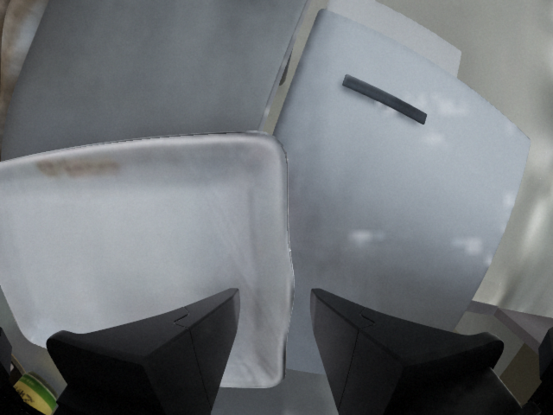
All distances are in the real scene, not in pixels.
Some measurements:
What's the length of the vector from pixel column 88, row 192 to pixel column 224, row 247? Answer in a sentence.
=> distance from pixel column 88, row 192 to pixel column 224, row 247 is roughly 75 mm
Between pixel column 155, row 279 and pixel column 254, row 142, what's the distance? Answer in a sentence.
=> The 3D distance between pixel column 155, row 279 and pixel column 254, row 142 comes to 84 mm.
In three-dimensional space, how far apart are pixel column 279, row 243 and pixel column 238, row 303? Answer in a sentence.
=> From pixel column 279, row 243 to pixel column 238, row 303 it is 31 mm.
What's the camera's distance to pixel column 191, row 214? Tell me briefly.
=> Pixel column 191, row 214 is at a depth of 113 mm.
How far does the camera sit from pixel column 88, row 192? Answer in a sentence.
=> In camera coordinates, pixel column 88, row 192 has a depth of 109 mm.
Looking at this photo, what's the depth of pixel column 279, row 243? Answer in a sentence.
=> Seen from the camera, pixel column 279, row 243 lies at a depth of 106 mm.
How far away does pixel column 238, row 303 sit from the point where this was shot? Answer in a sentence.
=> Seen from the camera, pixel column 238, row 303 lies at a depth of 104 mm.
